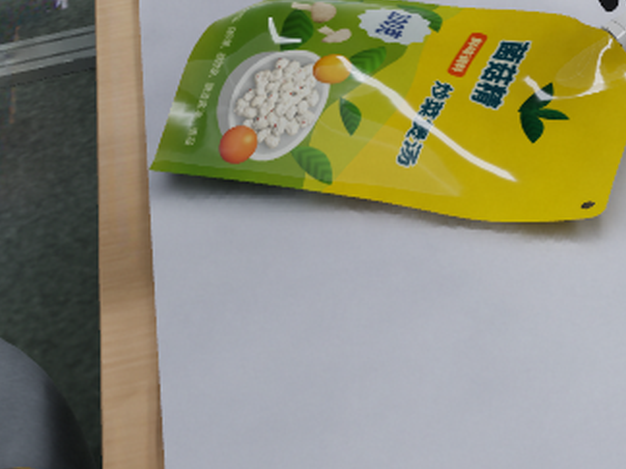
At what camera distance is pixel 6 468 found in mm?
1068

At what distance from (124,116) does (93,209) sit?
988 mm

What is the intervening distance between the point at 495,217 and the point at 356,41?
12.7 centimetres

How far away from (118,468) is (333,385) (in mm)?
85

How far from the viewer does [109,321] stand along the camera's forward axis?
65.1 cm

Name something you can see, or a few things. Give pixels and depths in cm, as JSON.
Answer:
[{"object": "yellow spouted pouch", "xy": [483, 105], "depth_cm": 67.8}]

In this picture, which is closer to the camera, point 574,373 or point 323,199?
point 574,373

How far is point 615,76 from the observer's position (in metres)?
0.684

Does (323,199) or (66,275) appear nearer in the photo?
(323,199)

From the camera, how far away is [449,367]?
0.570 metres

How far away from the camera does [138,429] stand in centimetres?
59.7

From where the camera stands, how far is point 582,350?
22.23 inches

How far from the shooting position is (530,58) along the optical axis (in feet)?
2.302

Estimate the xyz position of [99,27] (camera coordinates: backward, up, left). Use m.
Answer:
(-0.851, 0.113, 0.117)

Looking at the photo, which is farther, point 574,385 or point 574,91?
point 574,91

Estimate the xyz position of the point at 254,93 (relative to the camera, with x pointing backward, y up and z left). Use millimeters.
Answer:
(-685, 62, 26)

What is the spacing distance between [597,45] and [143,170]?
21.9cm

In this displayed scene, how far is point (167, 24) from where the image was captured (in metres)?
0.804
